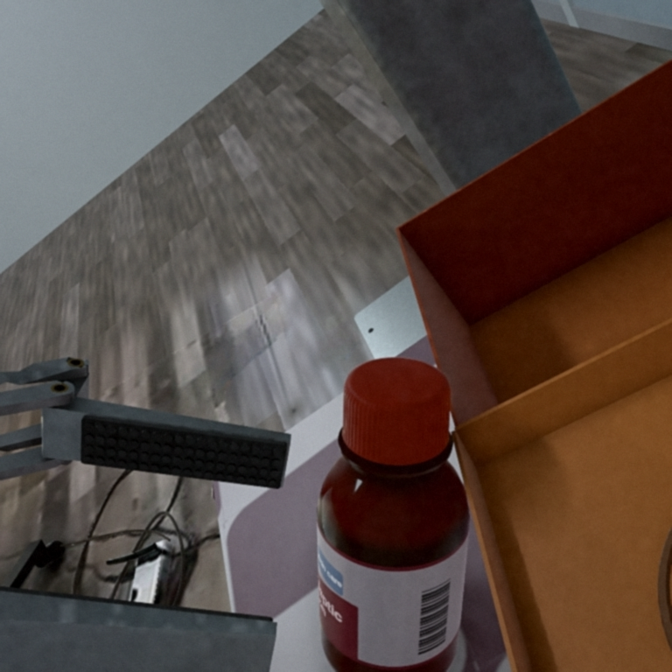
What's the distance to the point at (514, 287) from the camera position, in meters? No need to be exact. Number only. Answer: 0.33
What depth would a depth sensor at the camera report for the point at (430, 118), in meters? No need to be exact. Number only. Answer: 0.65
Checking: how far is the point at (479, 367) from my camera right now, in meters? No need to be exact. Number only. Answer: 0.31
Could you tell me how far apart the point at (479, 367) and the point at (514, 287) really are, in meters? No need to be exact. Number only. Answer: 0.05
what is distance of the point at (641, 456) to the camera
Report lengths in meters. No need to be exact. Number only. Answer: 0.18
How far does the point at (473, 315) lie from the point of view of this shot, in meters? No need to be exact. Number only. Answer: 0.34
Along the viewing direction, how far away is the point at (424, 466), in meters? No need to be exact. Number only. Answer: 0.20
